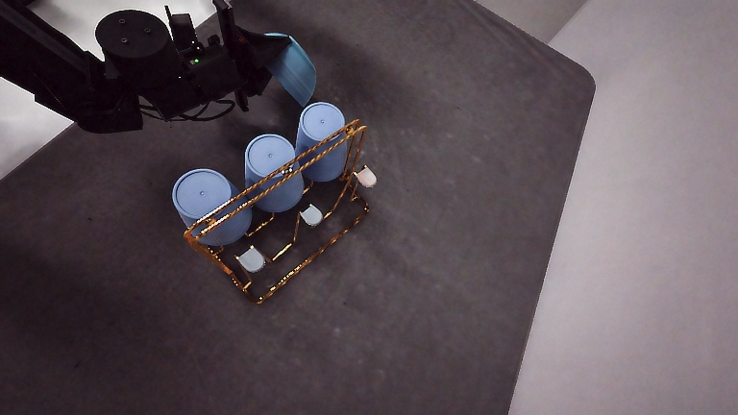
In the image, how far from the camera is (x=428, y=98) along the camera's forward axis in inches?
25.11

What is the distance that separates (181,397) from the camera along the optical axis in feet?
1.236

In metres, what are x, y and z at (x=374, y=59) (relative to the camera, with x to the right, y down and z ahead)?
(0.011, -0.313, 0.643)

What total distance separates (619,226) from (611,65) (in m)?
0.536

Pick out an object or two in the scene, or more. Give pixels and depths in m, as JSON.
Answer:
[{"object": "blue bowl", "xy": [290, 76], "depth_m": 0.445}, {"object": "gold wire cup rack", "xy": [247, 261], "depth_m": 0.310}]

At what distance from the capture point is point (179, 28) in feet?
1.295

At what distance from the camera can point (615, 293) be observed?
40.6 cm

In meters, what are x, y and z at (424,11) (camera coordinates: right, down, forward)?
(0.133, -0.472, 0.732)

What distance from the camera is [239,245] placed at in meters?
0.454

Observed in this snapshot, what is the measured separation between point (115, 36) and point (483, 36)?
739mm

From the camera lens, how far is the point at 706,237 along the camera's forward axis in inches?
13.43

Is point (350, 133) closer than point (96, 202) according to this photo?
Yes

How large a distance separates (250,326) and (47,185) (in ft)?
1.133

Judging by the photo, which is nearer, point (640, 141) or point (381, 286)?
point (381, 286)

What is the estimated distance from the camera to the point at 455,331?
47.9 cm

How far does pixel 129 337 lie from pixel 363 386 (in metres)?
0.310

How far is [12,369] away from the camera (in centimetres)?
35.3
